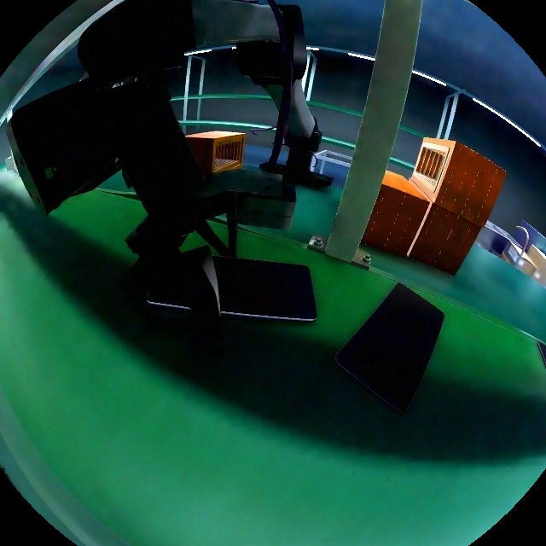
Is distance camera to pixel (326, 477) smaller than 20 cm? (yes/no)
Yes.

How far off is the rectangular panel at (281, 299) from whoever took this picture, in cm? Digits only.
23.2

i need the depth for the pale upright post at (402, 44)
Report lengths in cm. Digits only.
13.1

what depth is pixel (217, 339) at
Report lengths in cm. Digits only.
19.3

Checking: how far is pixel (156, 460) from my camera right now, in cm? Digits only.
10.4

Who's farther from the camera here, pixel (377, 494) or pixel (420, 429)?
pixel (420, 429)

